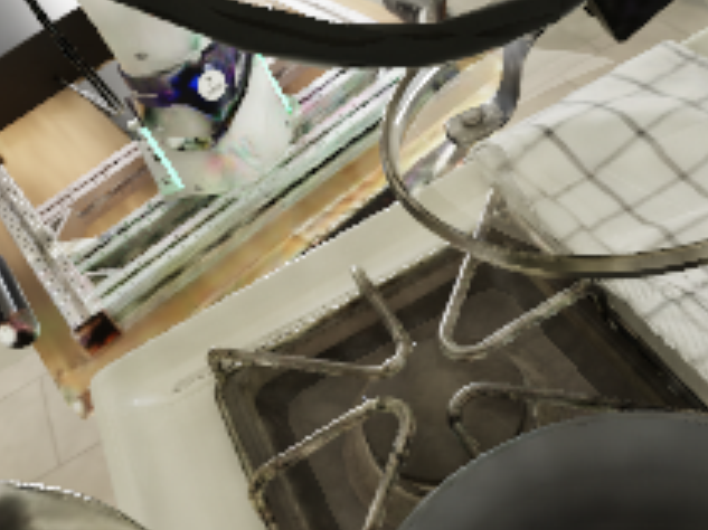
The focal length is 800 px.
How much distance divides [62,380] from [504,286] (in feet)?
1.67

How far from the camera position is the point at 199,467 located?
44.9cm

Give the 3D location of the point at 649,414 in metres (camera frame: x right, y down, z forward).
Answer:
(0.092, 0.047, 0.245)

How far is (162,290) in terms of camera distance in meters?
0.83

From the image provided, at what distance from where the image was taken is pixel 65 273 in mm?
855

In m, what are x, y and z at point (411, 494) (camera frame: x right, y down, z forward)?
(0.030, 0.120, 0.406)

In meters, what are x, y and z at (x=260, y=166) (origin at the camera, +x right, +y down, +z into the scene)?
(-0.099, -0.102, 0.846)

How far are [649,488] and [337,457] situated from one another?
0.21 m

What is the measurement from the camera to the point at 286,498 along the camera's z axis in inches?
16.27

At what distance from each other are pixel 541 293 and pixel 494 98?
221 millimetres

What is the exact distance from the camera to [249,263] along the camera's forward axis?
32.79 inches

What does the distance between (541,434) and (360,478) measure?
19.9cm

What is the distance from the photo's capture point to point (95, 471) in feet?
5.54

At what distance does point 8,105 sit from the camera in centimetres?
120.5

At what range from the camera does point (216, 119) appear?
80.5 cm

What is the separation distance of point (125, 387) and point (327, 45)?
1.430 feet

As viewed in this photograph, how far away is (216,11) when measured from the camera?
96 millimetres
